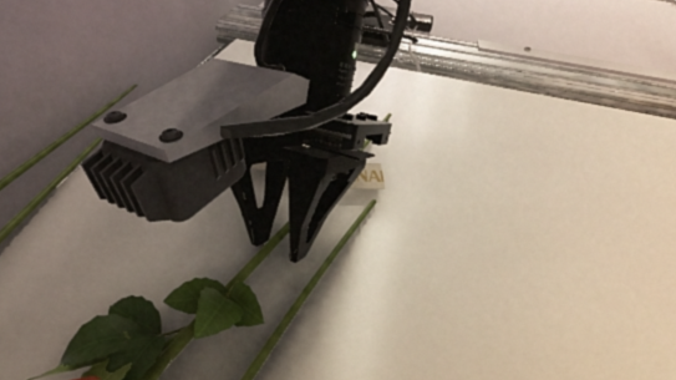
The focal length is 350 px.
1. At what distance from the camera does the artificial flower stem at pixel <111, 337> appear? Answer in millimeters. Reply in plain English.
About 173 mm.
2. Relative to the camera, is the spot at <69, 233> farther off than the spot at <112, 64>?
no
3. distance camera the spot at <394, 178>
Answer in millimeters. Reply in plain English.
Depth: 318 mm.
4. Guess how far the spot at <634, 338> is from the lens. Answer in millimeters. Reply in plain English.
The camera is 226 mm from the spot at <634, 338>.
